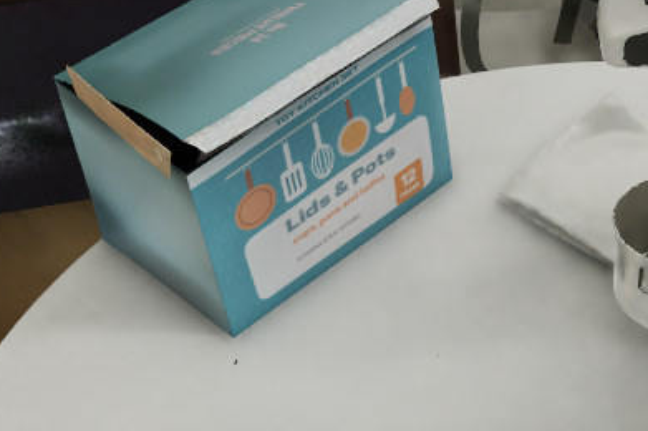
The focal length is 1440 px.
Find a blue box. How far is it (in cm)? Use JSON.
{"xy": [169, 120], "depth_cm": 92.5}
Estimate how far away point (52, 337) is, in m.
1.034
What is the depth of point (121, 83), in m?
0.978
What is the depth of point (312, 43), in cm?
98.3
